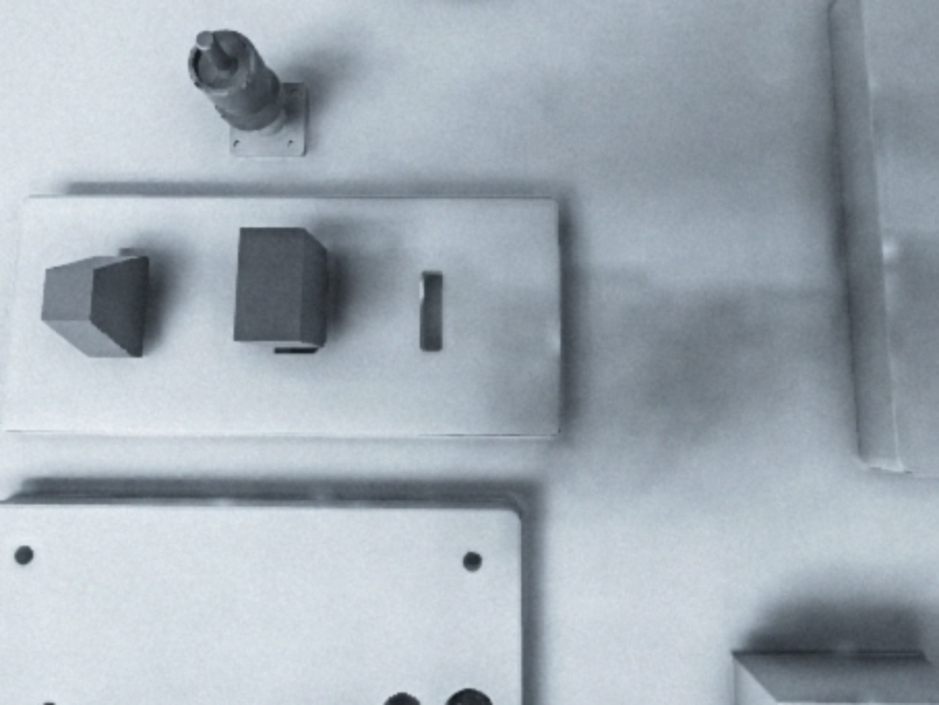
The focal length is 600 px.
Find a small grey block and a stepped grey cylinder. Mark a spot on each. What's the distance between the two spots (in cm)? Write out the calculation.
Small grey block: at (267, 317), depth: about 10.8 cm
Stepped grey cylinder: at (247, 102), depth: about 11.6 cm
Offset across the image: about 4.3 cm
Depth offset = 11.6 - 10.8 = 0.8 cm
Distance = sqrt(offset across the image^2 + depth offset^2) = sqrt(4.3^2 + 0.8^2) = 4.4 cm
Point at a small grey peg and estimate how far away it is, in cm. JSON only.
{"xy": [89, 300], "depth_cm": 10.8}
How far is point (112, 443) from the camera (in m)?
0.130
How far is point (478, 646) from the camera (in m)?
0.117
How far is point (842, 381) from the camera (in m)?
0.130
